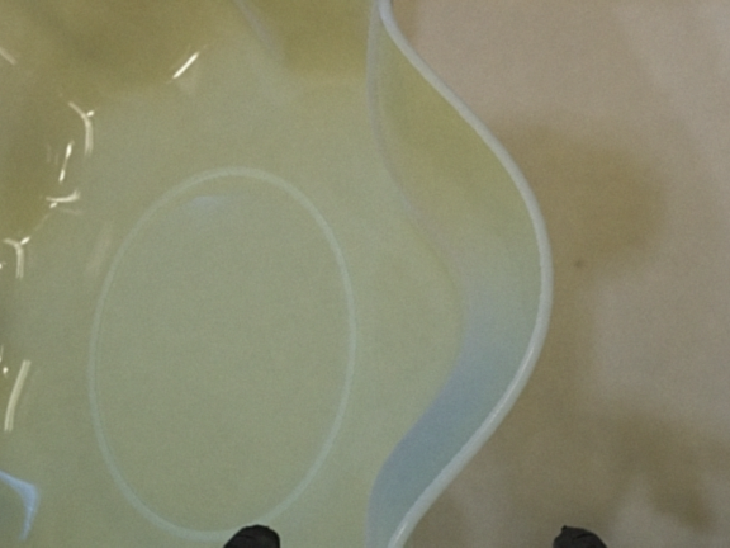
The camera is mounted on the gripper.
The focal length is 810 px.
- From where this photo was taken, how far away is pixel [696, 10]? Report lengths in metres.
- about 0.146 metres
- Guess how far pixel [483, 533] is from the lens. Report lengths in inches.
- about 6.1 inches
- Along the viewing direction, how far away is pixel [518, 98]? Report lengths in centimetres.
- about 16.5 centimetres
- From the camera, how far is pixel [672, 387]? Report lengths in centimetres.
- about 13.9 centimetres
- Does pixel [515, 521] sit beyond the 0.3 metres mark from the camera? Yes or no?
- no
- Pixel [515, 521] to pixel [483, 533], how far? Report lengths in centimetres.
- about 0.7 centimetres
